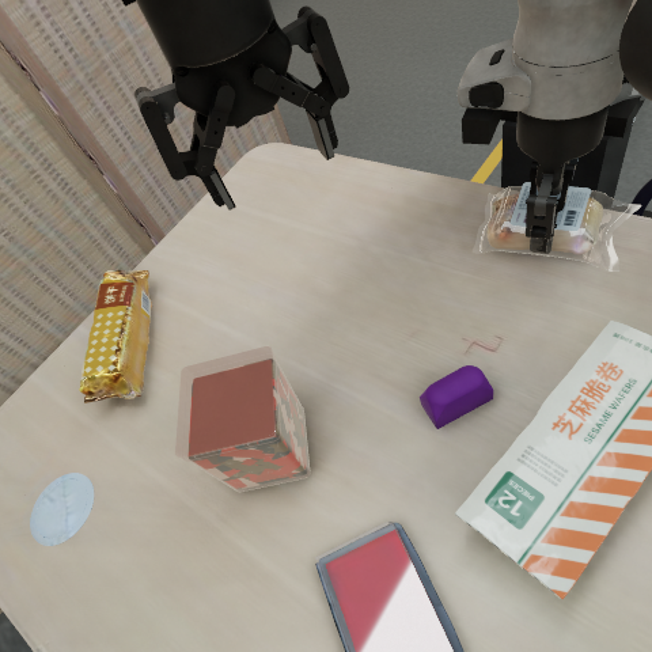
physical length of the purple toy block at (x=443, y=409):
6.5 centimetres
the red patterned container at (x=247, y=419)/the gold biscuit package at (x=120, y=348) closer to camera:
the red patterned container
distance the bread at (x=594, y=234) to the purple toy block at (x=443, y=409):
24.7 centimetres
